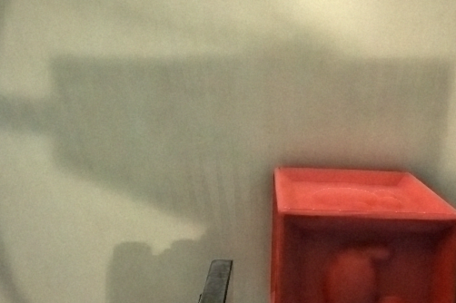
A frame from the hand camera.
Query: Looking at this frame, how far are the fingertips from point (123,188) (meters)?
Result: about 0.099 metres
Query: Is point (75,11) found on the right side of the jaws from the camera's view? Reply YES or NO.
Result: NO
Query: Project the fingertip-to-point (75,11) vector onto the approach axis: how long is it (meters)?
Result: about 0.034 metres
